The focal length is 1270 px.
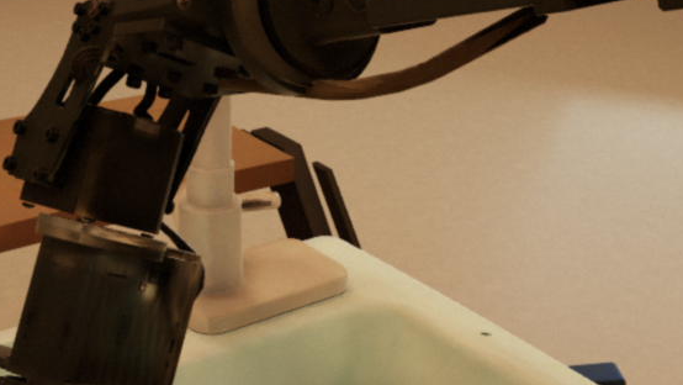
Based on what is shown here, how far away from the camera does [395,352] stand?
0.597m

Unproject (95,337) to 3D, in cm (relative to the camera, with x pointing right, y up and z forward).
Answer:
(-7.2, -4.2, 37.4)

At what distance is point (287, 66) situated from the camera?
323mm

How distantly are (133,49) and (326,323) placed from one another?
0.263 metres

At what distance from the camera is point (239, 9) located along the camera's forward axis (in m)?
0.313

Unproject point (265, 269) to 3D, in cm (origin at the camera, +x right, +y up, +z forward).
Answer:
(-3.6, -3.6, 60.3)

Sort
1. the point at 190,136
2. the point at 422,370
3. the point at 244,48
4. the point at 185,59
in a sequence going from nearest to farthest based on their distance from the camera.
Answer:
the point at 244,48 → the point at 185,59 → the point at 190,136 → the point at 422,370

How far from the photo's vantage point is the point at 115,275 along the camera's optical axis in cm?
37.6

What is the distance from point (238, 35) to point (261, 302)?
0.269 m

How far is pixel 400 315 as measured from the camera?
0.591m

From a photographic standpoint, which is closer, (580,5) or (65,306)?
(580,5)

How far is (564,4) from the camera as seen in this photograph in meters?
0.250

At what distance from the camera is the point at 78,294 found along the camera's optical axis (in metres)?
0.373

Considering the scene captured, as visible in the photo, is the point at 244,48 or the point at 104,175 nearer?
the point at 244,48

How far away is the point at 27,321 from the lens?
38.2 centimetres

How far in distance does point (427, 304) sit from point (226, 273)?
3.76 inches

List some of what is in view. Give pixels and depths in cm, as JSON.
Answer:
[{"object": "toy faucet", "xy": [275, 291], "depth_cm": 58.3}]

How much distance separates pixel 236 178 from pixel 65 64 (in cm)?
36.4
